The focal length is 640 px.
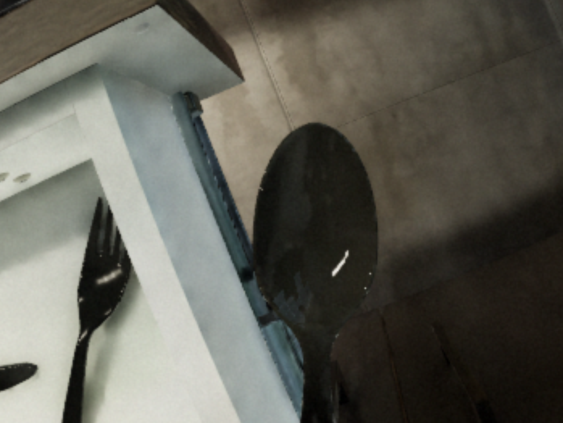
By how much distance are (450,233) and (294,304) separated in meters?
0.845

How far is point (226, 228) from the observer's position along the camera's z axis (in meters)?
0.272

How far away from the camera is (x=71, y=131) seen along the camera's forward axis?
0.704 feet

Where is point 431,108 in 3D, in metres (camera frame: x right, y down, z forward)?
(0.230, -0.157, 0.950)

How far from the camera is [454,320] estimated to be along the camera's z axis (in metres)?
0.680

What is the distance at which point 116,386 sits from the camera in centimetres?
28.4

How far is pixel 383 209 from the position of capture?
3.174 ft

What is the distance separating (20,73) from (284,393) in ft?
0.564

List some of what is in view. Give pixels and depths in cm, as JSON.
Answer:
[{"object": "black plastic fork", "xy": [113, 280], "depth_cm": 27.7}, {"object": "black spoon", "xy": [328, 230], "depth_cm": 15.8}, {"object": "dark brown panel", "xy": [537, 367], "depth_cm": 46.1}]

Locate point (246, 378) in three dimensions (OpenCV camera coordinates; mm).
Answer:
(-13, 59, 220)

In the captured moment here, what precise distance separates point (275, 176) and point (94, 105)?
0.248 feet

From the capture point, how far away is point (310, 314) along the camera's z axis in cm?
15.5

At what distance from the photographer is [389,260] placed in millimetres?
972

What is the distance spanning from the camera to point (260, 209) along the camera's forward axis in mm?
150
